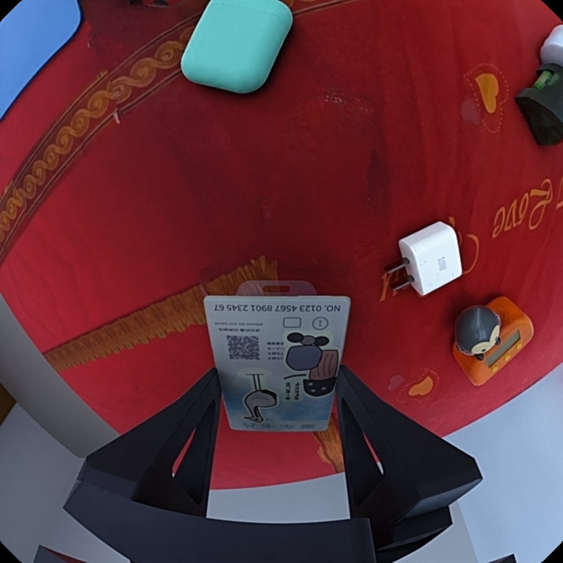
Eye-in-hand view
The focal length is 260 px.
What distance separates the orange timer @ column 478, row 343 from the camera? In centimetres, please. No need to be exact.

13 cm

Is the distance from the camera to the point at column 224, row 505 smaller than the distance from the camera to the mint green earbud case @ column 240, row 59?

no

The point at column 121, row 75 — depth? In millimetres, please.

98 mm

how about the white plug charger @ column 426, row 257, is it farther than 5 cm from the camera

yes

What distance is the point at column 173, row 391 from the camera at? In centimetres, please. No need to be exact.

20 cm

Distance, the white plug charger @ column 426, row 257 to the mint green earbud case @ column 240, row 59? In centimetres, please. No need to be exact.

14 cm

